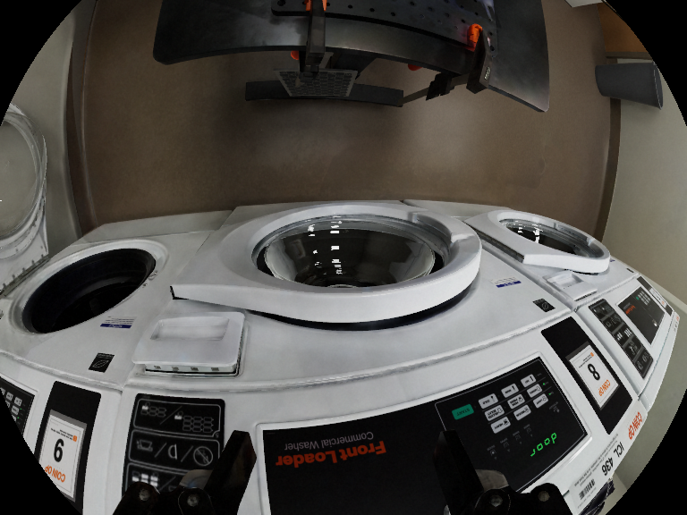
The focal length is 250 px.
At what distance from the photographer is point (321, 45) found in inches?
6.95

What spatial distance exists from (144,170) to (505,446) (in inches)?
52.15

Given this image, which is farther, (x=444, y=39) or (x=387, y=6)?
(x=444, y=39)

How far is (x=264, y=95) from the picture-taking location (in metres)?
0.75

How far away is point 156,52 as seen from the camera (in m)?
0.17

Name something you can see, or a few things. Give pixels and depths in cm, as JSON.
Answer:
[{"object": "washer detergent drawer", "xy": [188, 347], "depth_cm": 23.0}, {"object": "washer door", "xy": [315, 242], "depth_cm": 64.9}]

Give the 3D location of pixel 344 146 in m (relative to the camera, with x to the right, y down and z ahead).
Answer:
(0.005, -0.455, 0.968)

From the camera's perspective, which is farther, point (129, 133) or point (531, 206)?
point (531, 206)

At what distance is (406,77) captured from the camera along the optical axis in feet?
2.88

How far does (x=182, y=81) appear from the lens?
701mm

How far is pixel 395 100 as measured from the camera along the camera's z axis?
2.760ft

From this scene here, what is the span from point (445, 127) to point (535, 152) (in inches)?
28.24

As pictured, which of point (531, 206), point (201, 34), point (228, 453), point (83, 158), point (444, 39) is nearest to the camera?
point (228, 453)

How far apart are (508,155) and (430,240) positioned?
3.499 feet

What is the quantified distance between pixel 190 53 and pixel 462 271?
1.471ft

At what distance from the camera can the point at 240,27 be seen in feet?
0.59

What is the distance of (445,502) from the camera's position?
0.408 feet

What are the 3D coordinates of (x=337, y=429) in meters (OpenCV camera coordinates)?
(-0.005, 0.150, 0.186)
